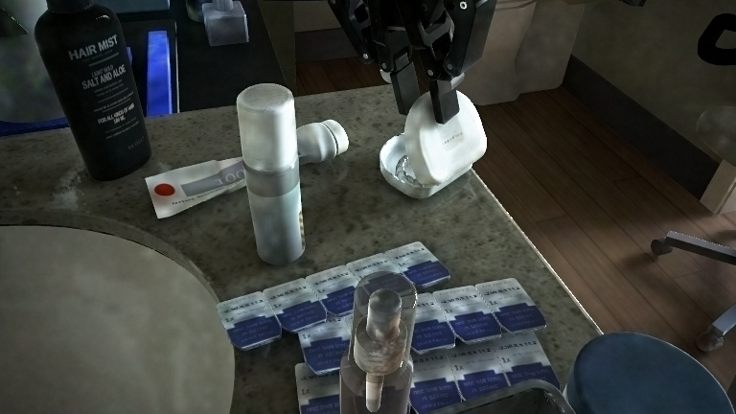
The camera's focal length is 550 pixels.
**Question:** Compare pixel (501, 82) with the white container at (433, 144): which one is closer to the camera?
**Answer:** the white container at (433, 144)

**Question:** Compare the toothpaste tube at (175, 199) with pixel (641, 124): which one is closer to the camera?
**Answer:** the toothpaste tube at (175, 199)

**Question:** Compare pixel (13, 13) with the small bottle at (278, 237): which one is closer to the camera?
**Answer:** the small bottle at (278, 237)

